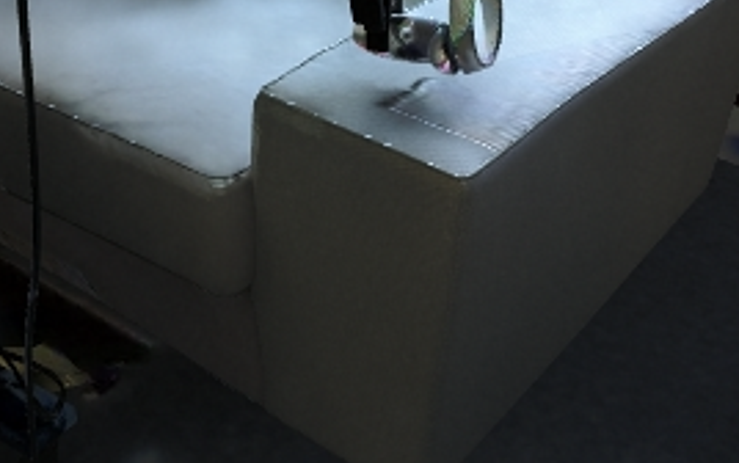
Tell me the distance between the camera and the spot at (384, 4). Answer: 837 mm
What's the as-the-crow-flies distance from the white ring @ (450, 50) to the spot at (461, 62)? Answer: 16 mm
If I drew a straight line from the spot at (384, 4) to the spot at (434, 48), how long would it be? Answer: 61 mm
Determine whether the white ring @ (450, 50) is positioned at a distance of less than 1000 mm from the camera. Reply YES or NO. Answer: YES
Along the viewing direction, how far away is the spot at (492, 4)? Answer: 907 mm
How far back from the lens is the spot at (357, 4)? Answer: 809 mm
